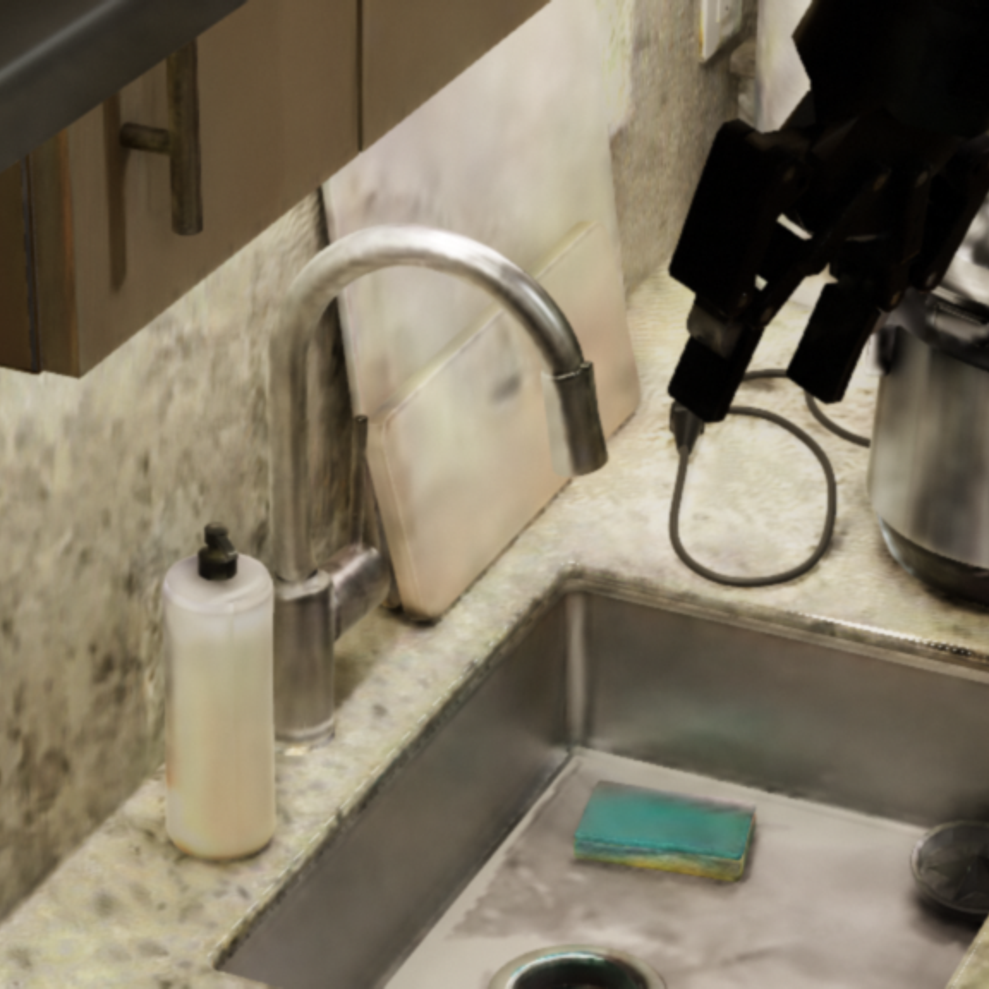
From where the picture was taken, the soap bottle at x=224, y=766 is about 7.4 ft away.
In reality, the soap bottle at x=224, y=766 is 0.2 ft wide.
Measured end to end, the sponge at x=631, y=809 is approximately 0.4 ft.
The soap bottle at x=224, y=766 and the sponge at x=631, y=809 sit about 1.3 ft from each other.
